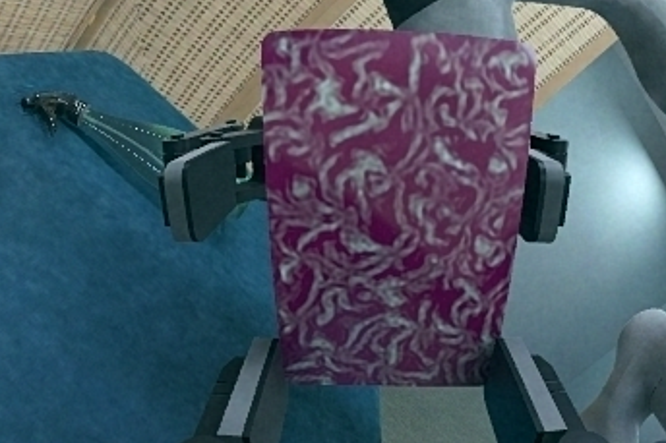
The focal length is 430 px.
Prompt: Would you mind estimating how wide the pink patterned rectangle at pixel [376, 128] is? Roughly is fine.
Response: 6 cm

Prompt: Give me the range from the camera to the green bottle at pixel [140, 138]. Roughly is fine.
Response: 44 cm

Prompt: Estimate the camera's range to the pink patterned rectangle at pixel [376, 128]. Roughly is fine.
Response: 9 cm

